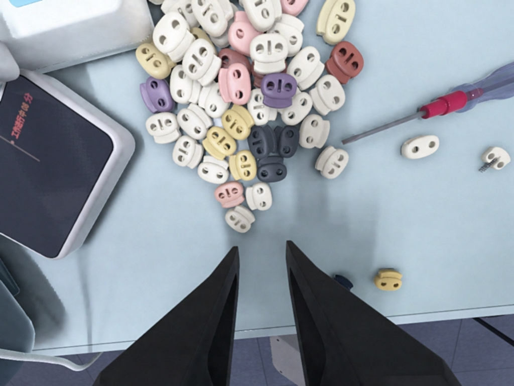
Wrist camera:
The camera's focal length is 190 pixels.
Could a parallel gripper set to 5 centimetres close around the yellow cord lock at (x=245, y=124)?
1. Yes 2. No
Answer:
1
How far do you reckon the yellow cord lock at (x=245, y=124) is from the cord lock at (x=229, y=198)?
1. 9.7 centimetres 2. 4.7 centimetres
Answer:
2
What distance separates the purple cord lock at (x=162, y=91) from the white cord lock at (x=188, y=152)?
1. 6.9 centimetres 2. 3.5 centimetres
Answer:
2
